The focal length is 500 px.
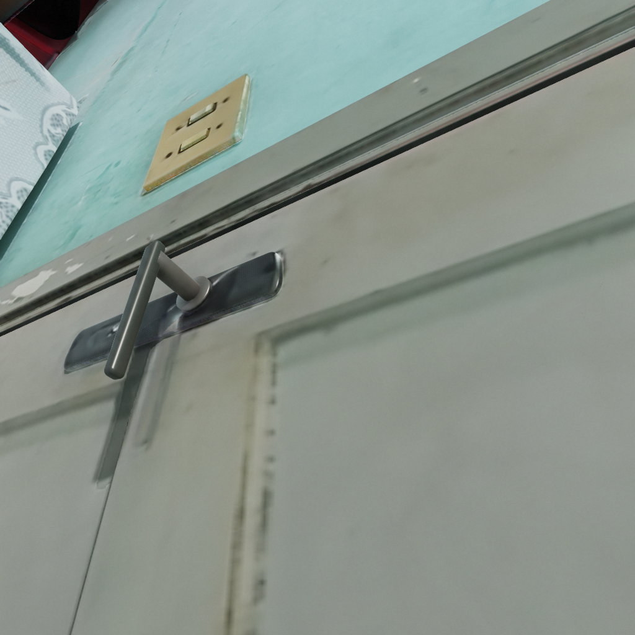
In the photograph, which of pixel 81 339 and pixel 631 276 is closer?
pixel 631 276

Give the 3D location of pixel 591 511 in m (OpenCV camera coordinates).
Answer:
(0.084, 0.060, 0.153)

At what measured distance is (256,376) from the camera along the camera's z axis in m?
0.251

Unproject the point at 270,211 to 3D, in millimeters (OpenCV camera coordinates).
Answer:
(-31, -70, 329)

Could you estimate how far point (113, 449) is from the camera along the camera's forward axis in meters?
0.287

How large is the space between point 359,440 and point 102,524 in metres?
0.139

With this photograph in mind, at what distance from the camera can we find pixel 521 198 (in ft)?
0.738

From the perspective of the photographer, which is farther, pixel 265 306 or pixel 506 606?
pixel 265 306

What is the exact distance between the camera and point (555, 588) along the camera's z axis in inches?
5.77

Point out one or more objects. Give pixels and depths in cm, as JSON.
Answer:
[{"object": "door handle", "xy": [236, 294], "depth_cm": 28.6}, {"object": "double light switch", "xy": [211, 120], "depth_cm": 46.8}]

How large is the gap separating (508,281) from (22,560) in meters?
0.293

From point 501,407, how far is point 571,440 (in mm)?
26

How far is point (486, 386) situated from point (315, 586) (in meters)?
0.098

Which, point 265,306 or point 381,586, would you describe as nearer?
point 381,586

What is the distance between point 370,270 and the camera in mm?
249

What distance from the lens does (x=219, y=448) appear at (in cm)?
23.4

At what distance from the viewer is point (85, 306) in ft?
1.276

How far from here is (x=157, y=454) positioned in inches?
10.00
